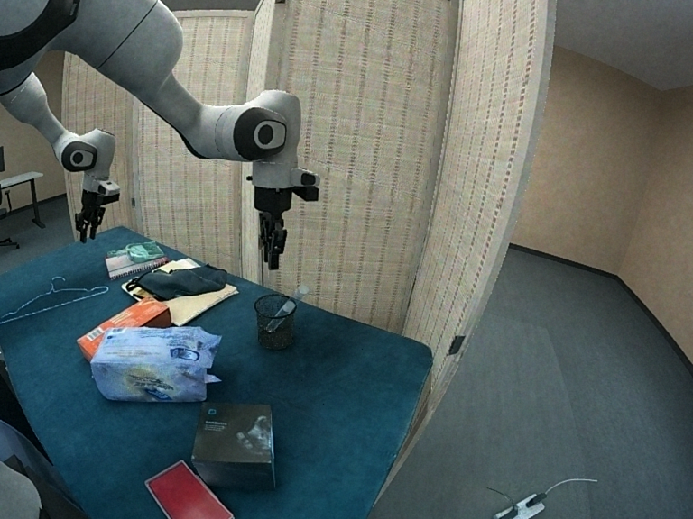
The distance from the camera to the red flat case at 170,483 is 31 centimeters.
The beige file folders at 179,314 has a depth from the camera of 67 centimeters.
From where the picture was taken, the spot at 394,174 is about 85 centimeters away.
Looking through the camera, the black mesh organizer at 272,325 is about 61 centimeters away.
